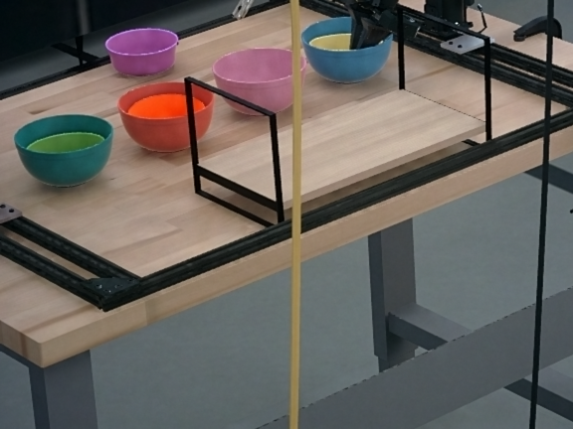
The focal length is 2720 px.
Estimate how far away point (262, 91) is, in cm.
416.6
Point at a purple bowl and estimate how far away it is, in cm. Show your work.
Pixel: (161, 51)
Edges: (108, 52), (176, 52)
Size in pixels = 176 - 108 = 68 px
True size ≈ 10.9 cm
Depth = focal length · true size / size in pixels = 2720 · 10.9 / 68 = 436.0 cm
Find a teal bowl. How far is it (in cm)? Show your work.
Pixel: (92, 165)
Edges: (17, 150), (111, 150)
Size in pixels = 111 - 17 = 94 px
True size ≈ 13.6 cm
Depth = focal length · true size / size in pixels = 2720 · 13.6 / 94 = 393.5 cm
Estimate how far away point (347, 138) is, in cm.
401.7
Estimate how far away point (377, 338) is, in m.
4.978
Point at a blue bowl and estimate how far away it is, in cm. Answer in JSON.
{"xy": [346, 73], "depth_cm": 428.8}
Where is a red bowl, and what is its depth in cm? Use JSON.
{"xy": [171, 136], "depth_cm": 406.3}
